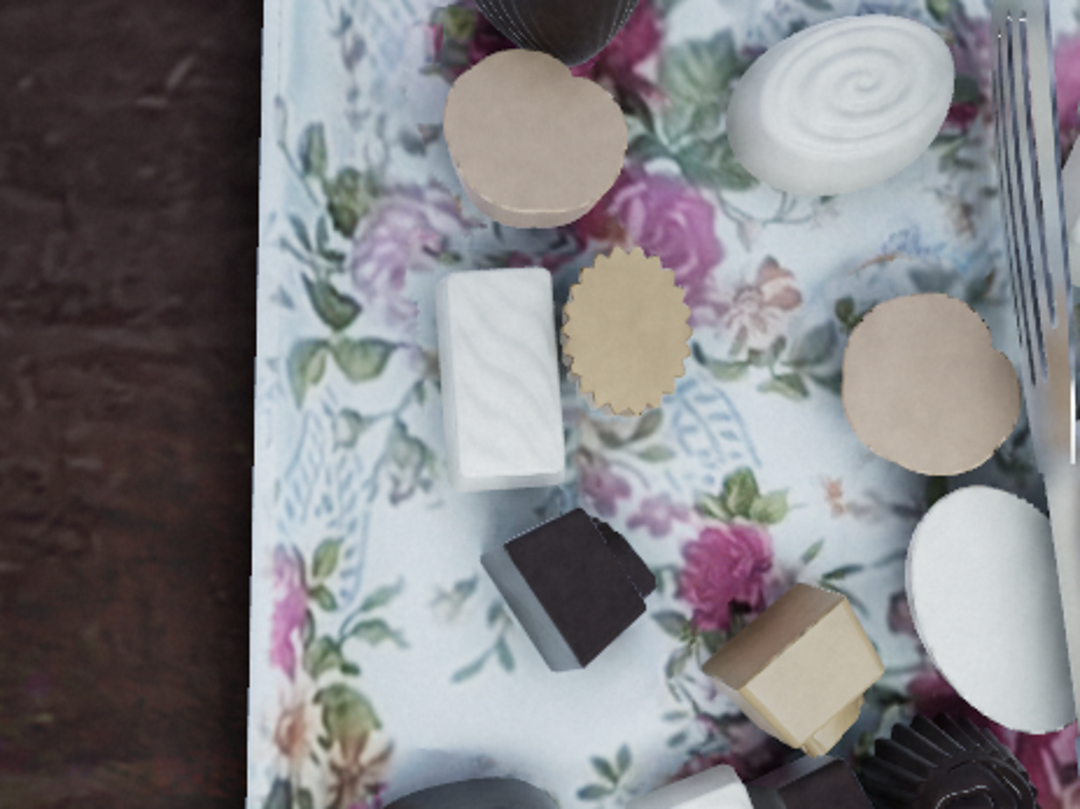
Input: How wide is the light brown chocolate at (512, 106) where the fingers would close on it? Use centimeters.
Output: roughly 3 cm
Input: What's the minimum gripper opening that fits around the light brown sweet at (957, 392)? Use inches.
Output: roughly 1 in
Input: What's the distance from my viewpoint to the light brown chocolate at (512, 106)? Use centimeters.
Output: roughly 26 cm
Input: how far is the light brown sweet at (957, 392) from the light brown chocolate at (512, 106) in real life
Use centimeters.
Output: roughly 8 cm
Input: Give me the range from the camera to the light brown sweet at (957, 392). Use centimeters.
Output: roughly 26 cm
